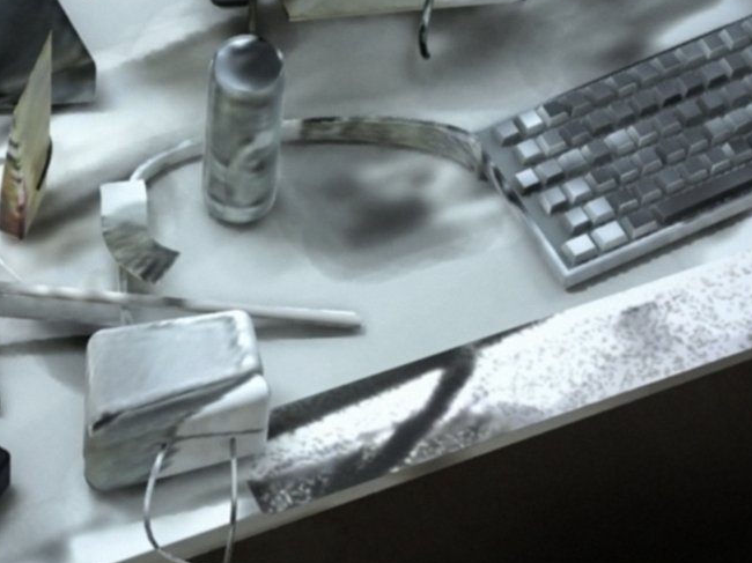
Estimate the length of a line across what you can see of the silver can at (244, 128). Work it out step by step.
Real size ≈ 5.1 cm
Opposite edges: (204, 125), (281, 131)
Apparent size = √((281 - 204)² + (131 - 125)²) = 77 px
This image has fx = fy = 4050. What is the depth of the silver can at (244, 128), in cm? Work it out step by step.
Distance = focal length × real size / apparent size = 4050 × 5.1 / 77 = 268.2 cm
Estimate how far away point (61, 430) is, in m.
2.693
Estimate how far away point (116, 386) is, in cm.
263.1
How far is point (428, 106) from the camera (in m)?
2.865
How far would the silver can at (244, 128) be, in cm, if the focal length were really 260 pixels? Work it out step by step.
Distance = focal length × real size / apparent size = 260 × 5.1 / 77 = 17.2 cm
